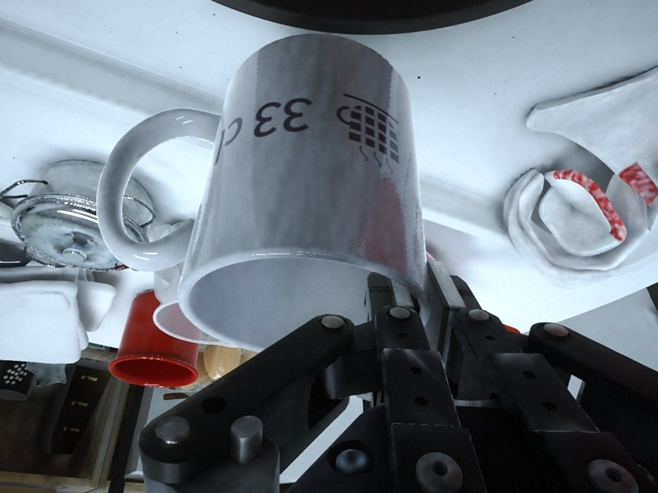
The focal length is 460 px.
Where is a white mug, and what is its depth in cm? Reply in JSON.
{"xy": [335, 126], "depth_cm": 14.3}
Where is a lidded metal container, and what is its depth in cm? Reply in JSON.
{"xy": [80, 172], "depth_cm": 33.2}
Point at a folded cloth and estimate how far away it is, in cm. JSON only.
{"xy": [25, 343], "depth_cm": 44.7}
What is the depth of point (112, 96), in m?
0.264
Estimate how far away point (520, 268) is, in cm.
47.0
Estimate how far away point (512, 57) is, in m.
0.273
